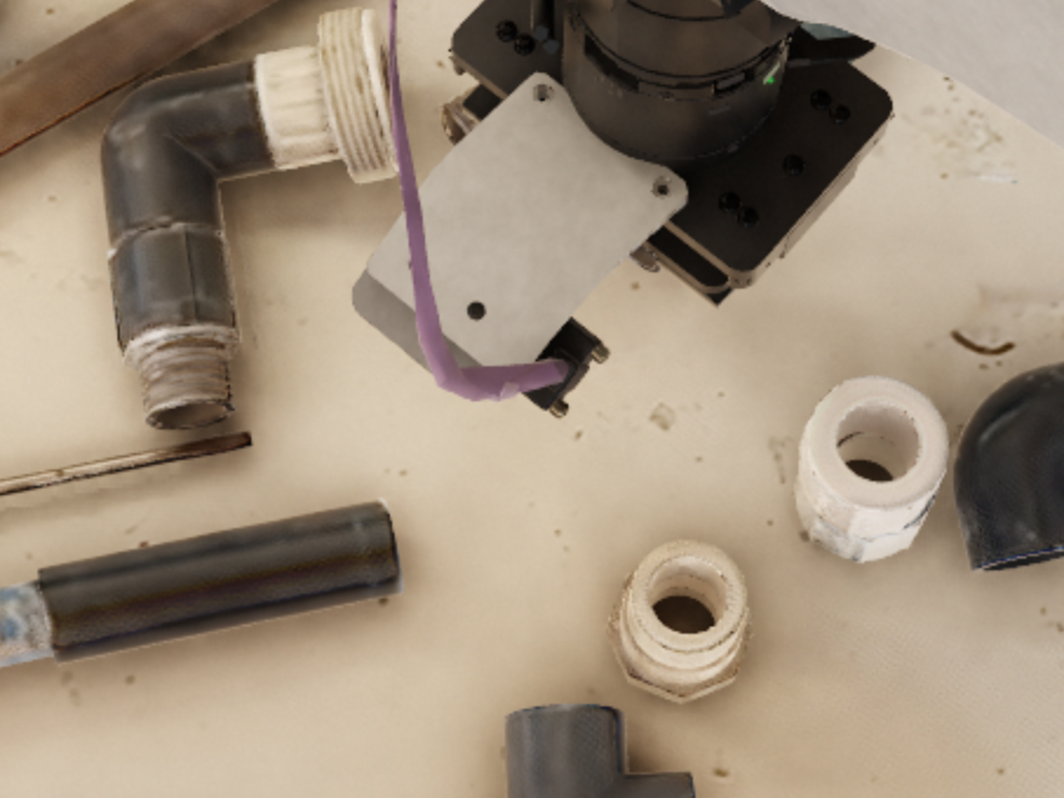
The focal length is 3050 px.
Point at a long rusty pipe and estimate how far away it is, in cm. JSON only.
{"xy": [193, 3], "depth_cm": 90.3}
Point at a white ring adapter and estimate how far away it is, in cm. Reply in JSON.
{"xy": [832, 487], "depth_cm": 82.1}
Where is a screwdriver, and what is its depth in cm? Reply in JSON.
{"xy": [83, 472], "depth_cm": 86.1}
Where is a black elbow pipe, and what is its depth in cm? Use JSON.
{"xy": [325, 83], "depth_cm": 87.3}
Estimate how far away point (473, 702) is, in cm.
85.1
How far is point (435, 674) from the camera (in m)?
0.85
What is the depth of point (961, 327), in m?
0.90
